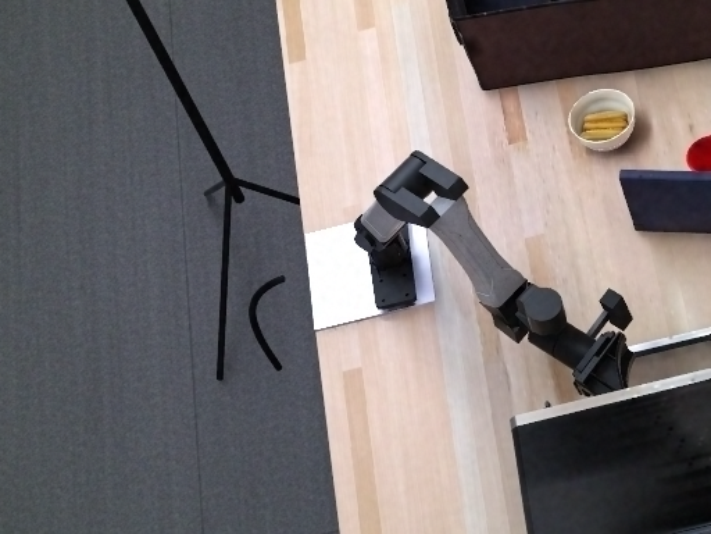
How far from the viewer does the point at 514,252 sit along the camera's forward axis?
13.512ft

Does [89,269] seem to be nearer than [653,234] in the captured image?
No

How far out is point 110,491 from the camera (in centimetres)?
504.5

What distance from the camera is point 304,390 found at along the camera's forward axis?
505.2 centimetres

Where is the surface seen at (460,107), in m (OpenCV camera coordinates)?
(0.180, -0.272, 4.325)

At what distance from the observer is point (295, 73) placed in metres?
4.478

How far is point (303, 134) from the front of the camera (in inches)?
172.87

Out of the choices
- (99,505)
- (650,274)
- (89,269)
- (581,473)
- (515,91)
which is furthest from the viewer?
(89,269)

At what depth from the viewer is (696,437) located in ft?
11.715

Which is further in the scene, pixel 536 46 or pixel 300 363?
pixel 300 363

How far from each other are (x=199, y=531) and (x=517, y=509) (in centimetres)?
122.9

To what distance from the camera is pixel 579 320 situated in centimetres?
400.6

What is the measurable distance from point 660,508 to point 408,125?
105.0cm

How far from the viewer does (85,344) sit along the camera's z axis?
17.314 ft

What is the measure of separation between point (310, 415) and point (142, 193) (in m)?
0.742

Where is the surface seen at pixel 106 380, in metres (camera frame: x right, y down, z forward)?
(-0.514, 0.233, 5.208)

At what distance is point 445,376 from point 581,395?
0.230m
